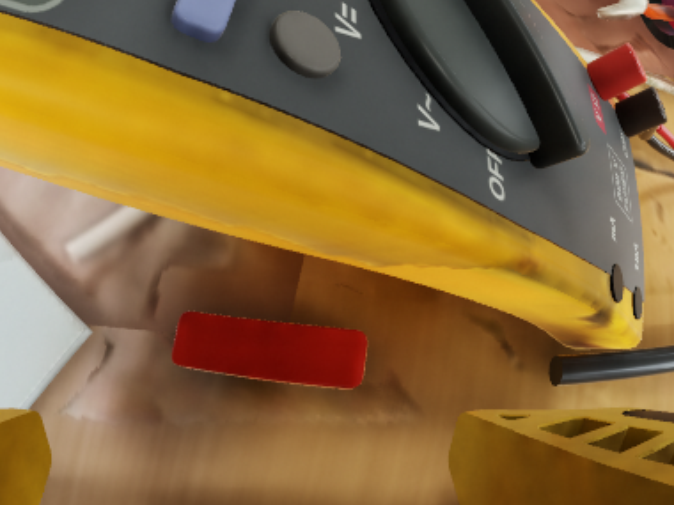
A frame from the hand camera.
Camera distance of the yellow multimeter at 396,94?
a. 4 inches
b. 3 inches
c. 2 inches
d. 6 inches
Answer: c.
Please determine how far apart the yellow multimeter at 396,94 and the small red block at 270,344 are.
a. 3 inches
b. 2 inches
c. 5 inches
d. 9 inches
Answer: a.
What's the distance to the small red block at 270,344 from the camera position?
a. 4 inches
b. 6 inches
c. 3 inches
Answer: a.
Which is farther away in this picture, the point at 556,459 or the point at 23,64?
a. the point at 23,64
b. the point at 556,459
Answer: b.
How much farther into the scene does the point at 0,256 lie than the point at 110,38?
a. 3 inches
b. 2 inches
Answer: a.
What's the z-distance of the point at 203,206 from the camera?
a. 2 inches
b. 1 inch
Answer: a.
